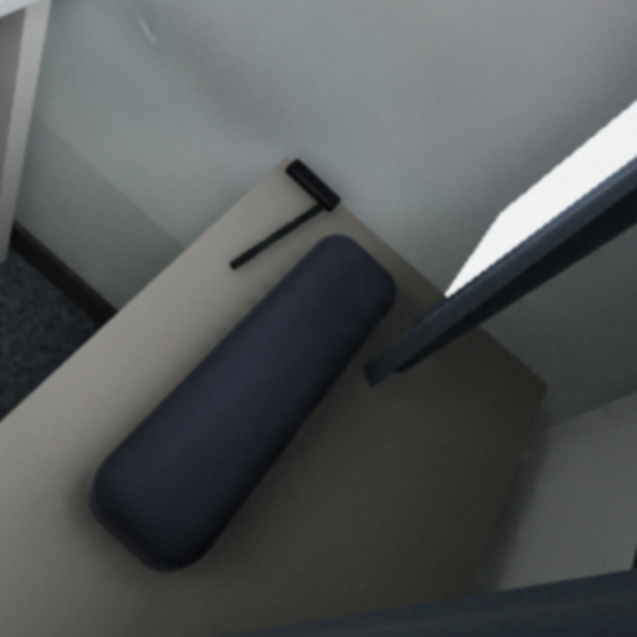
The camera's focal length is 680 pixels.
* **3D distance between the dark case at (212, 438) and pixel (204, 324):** 162 millimetres
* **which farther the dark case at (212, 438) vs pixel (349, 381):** pixel (349, 381)
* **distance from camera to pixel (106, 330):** 622 millimetres
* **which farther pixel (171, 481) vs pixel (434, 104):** pixel (434, 104)
